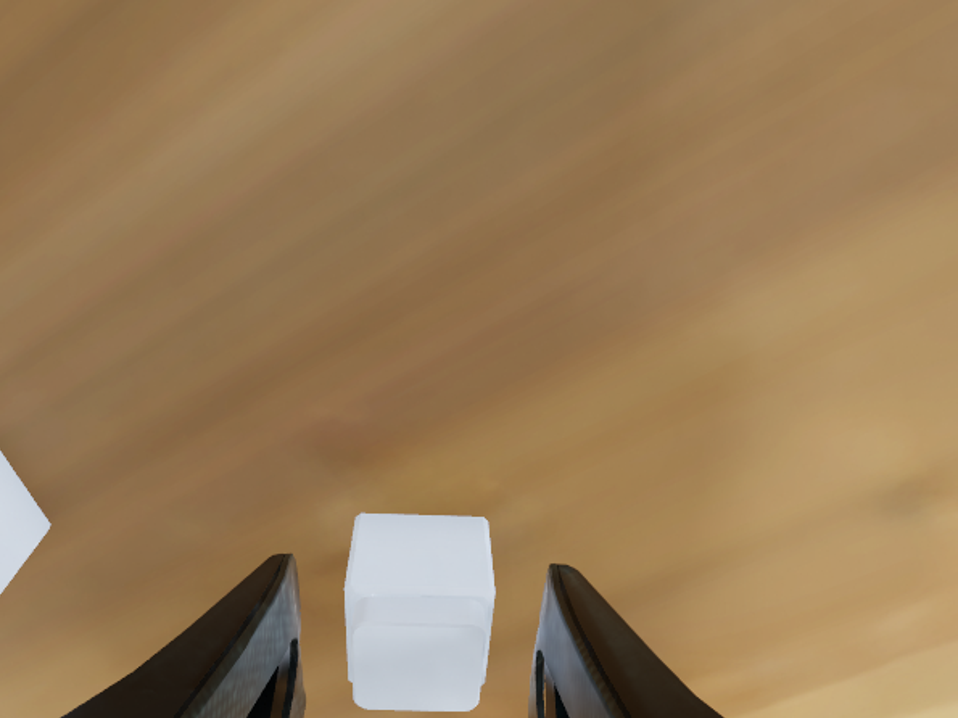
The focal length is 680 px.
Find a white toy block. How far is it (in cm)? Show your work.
Pixel: (440, 609)
Opposite edges: (416, 709), (422, 515)
Span in pixels = √((422 − 416)² + (709 − 515)²) = 194 px
Physical span ≈ 2.7 cm
Distance = focal length × physical span / span in pixels = 680 × 2.7 / 194 = 9.5 cm
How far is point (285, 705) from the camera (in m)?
0.090
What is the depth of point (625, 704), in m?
0.064
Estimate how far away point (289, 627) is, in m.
0.090
